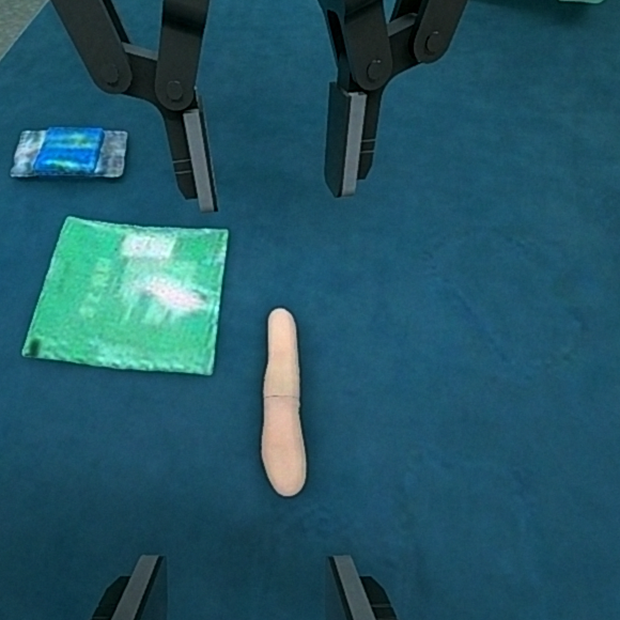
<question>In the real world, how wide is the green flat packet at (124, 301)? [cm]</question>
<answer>9.7 cm</answer>
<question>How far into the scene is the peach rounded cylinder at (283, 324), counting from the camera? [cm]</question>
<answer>20.5 cm</answer>
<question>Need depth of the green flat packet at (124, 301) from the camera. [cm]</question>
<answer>21.9 cm</answer>
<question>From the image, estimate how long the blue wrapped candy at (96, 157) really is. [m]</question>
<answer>0.069 m</answer>
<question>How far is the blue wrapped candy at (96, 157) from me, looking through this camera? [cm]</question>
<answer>25.8 cm</answer>
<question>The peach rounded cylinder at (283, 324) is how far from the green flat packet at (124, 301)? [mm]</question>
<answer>86 mm</answer>
